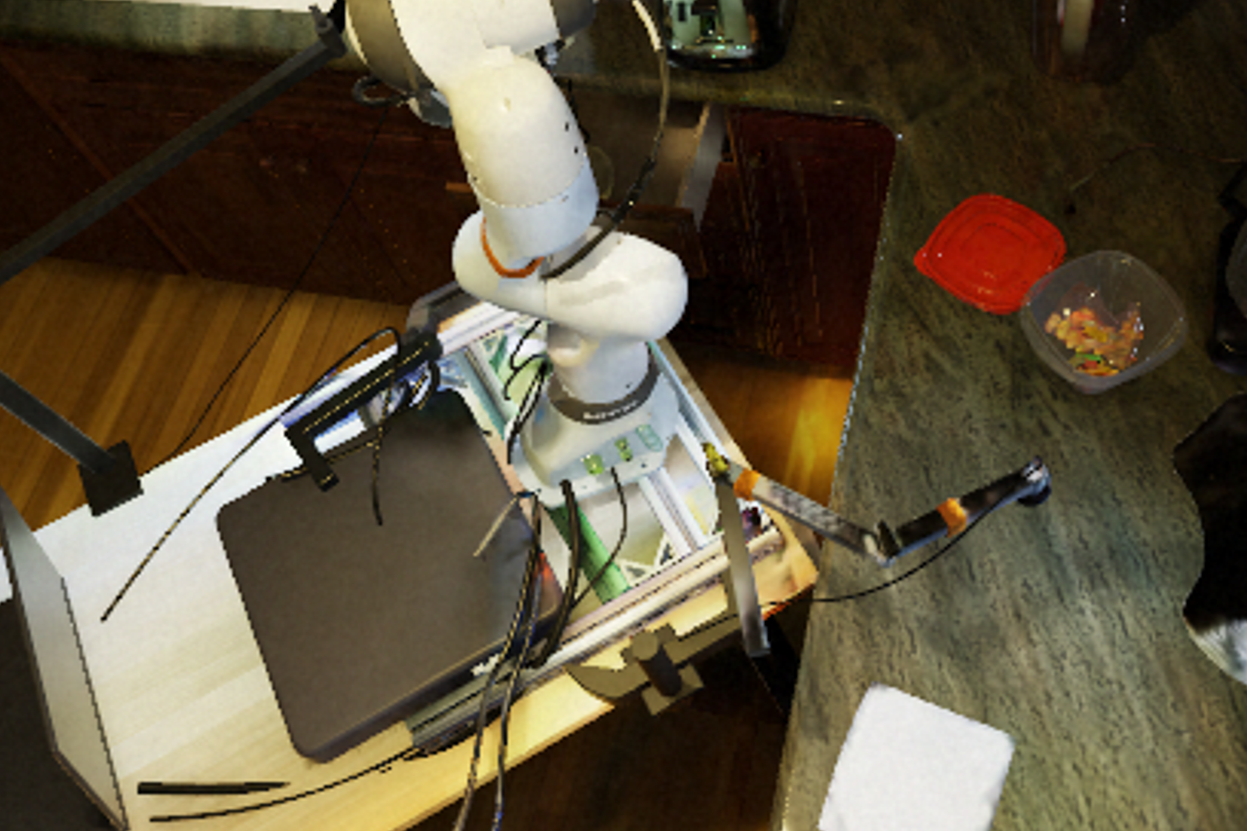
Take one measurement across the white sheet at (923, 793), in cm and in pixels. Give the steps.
Real span ≈ 16.1 cm
Opposite edges: (838, 761), (992, 819)
Span in pixels = √((992 - 838)² + (819 - 761)²) = 165 px
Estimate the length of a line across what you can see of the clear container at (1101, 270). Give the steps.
Real span ≈ 17.6 cm
Opposite edges: (1036, 352), (1170, 285)
Span in pixels = √((1170 - 1036)² + (352 - 285)²) = 150 px
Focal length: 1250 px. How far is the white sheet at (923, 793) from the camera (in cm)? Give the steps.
Depth = focal length × real span / span in pixels = 1250 × 16.1 / 165 = 122.0 cm
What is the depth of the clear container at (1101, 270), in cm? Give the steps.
Depth = focal length × real span / span in pixels = 1250 × 17.6 / 150 = 146.7 cm
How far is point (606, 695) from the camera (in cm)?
142.2
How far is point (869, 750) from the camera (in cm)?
128.2
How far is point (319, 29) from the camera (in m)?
1.486
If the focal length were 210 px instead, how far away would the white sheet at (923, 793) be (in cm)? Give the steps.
Depth = focal length × real span / span in pixels = 210 × 16.1 / 165 = 20.5 cm
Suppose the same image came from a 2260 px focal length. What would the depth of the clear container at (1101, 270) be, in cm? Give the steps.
Depth = focal length × real span / span in pixels = 2260 × 17.6 / 150 = 265.2 cm
